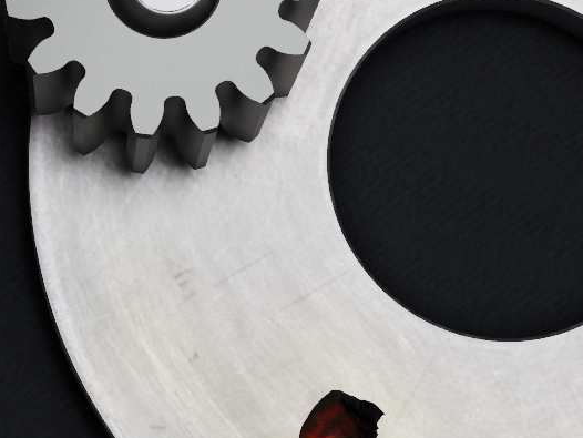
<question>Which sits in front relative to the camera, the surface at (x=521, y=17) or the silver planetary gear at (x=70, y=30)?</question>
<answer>The silver planetary gear at (x=70, y=30), by the look of it.</answer>
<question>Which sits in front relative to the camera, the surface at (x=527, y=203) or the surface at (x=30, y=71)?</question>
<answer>The surface at (x=30, y=71), by the look of it.</answer>
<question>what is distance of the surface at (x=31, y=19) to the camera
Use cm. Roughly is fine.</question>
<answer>Roughly 25 centimeters from the viewpoint.</answer>
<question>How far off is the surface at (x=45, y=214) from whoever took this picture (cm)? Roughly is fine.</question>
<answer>Roughly 28 centimeters.</answer>
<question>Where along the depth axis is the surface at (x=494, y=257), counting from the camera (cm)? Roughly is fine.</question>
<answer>Estimated at 29 centimeters.</answer>
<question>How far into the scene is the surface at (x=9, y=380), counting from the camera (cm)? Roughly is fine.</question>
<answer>Looks like 28 centimeters.</answer>
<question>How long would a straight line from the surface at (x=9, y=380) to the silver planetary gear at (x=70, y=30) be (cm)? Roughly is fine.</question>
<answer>Just about 6 centimeters.</answer>
